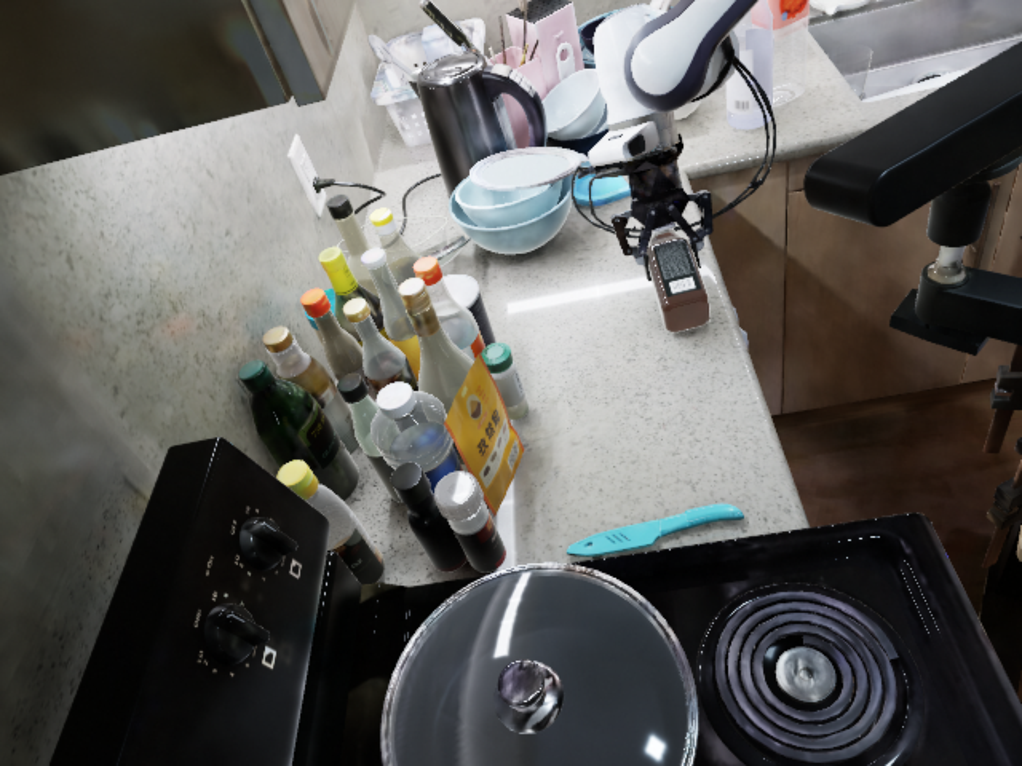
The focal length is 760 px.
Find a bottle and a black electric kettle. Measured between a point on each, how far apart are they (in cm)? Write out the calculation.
Bottle: at (681, 281), depth ~ 103.0 cm
Black electric kettle: at (476, 112), depth ~ 129.1 cm
Difference in the image plane ~ 43.5 cm
Depth difference = 129.1 - 103.0 = 26.1 cm
Total distance = sqrt(difference in the image plane**2 + depth difference**2) = sqrt(43.5**2 + 26.1**2) = 50.7 cm
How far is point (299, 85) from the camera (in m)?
0.440
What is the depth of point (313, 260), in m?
1.177
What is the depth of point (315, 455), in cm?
92.7
